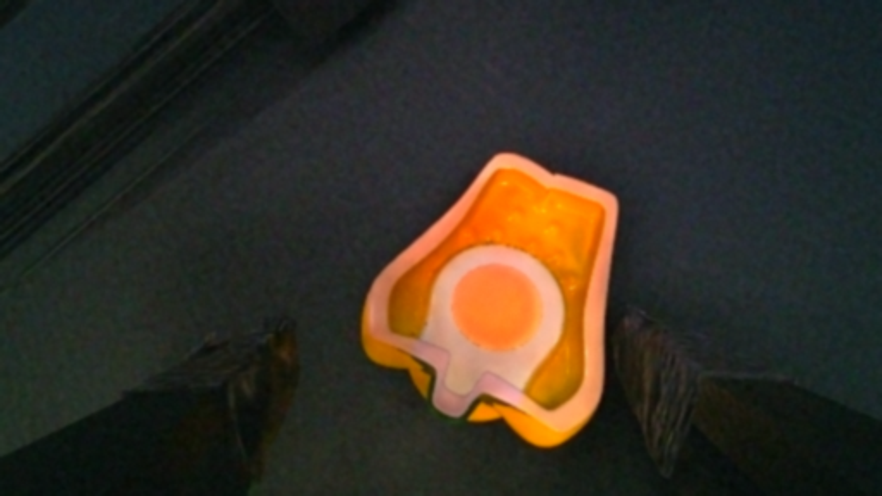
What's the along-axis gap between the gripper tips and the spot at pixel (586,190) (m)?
0.021 metres

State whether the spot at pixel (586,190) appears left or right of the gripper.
Right

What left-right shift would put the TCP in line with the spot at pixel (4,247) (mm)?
Left 181 millimetres

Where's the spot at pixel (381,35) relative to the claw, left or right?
Left

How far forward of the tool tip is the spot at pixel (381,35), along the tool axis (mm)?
104 millimetres

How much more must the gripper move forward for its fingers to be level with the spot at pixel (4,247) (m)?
0.085 metres

